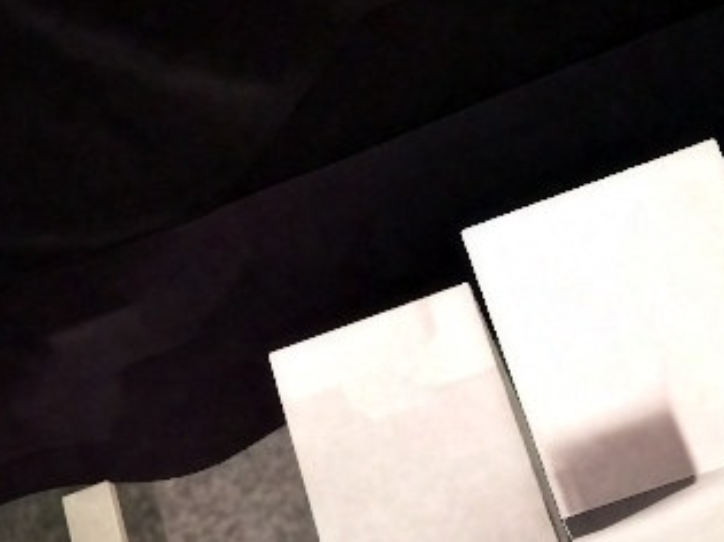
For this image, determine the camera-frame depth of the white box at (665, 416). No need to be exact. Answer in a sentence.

The depth is 1.2 m.

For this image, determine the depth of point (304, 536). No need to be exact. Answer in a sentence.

The depth is 1.9 m.

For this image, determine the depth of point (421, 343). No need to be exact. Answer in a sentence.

The depth is 1.3 m.

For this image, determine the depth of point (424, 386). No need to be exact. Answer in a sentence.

The depth is 1.3 m.

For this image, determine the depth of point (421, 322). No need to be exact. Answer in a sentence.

The depth is 1.3 m.

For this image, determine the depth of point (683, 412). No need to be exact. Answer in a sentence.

The depth is 1.2 m.

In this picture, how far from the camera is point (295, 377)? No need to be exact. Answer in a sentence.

The camera is 1.3 m from point (295, 377).

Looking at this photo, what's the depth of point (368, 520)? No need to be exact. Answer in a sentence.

Its depth is about 1.3 m.

